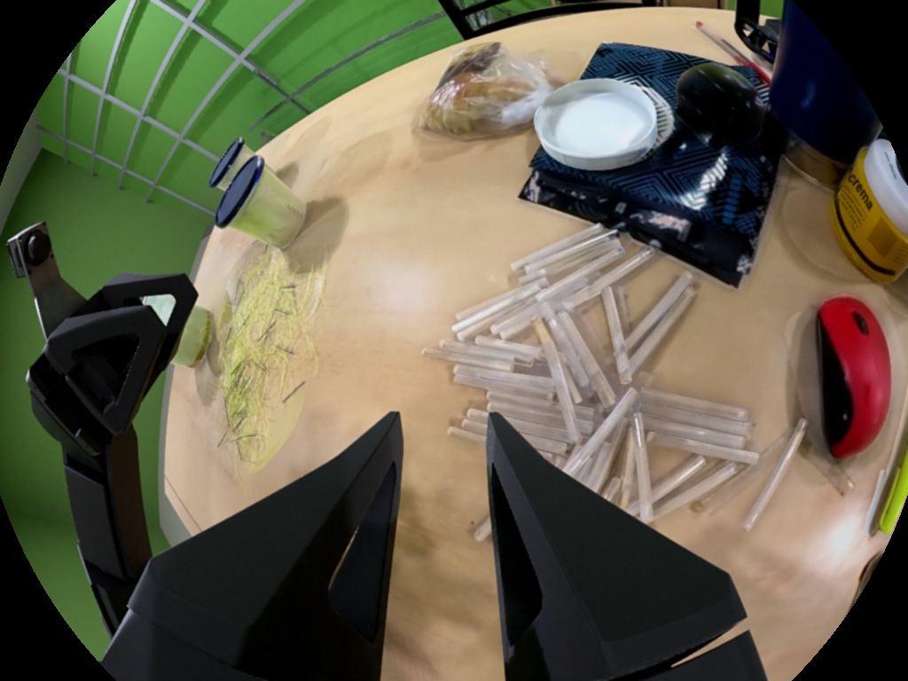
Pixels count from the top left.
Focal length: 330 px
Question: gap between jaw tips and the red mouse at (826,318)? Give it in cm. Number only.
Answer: 21.5

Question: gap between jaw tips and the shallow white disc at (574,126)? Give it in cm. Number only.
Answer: 25.6

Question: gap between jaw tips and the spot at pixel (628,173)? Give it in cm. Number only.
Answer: 21.9

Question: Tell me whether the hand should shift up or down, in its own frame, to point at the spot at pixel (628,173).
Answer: up

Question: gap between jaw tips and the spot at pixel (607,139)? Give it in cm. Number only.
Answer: 24.1

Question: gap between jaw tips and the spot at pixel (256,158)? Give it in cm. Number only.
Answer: 41.5

